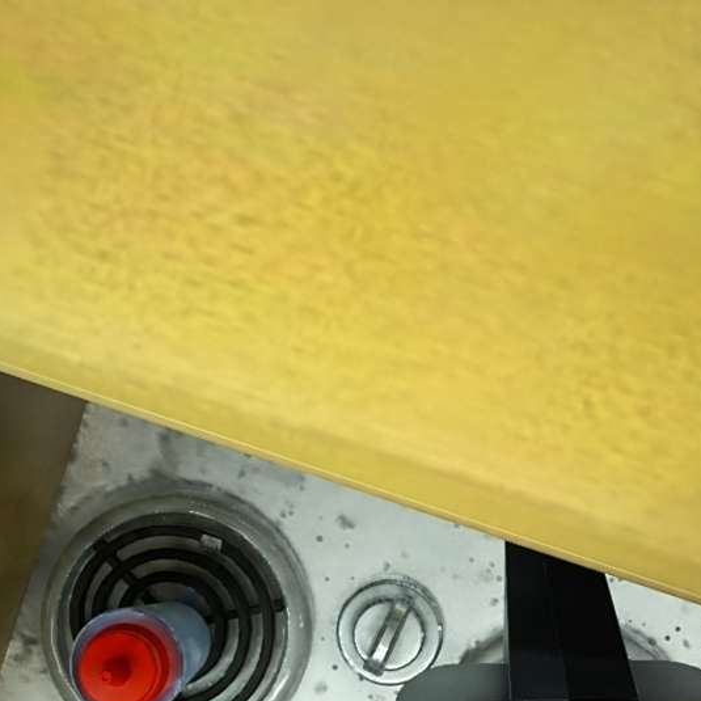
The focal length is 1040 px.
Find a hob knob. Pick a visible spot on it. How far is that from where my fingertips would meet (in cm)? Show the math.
Where the fingertips would meet: pixel (541, 600), depth: about 14.2 cm
Hob knob: pixel (392, 634), depth: about 50.1 cm
Ahead = object depth - fingertip depth = 50.1 - 14.2 = 35.9 cm
Right of the fingertips: about -4.3 cm
Down from the fingertips: about 5.0 cm
Total distance = sqrt(ahead^2 + right^2 + down^2) = sqrt(35.9^2 + (-4.3)^2 + 5.0^2) = 36.5 cm
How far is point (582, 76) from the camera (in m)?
0.099
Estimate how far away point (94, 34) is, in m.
0.099
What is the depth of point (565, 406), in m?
0.099
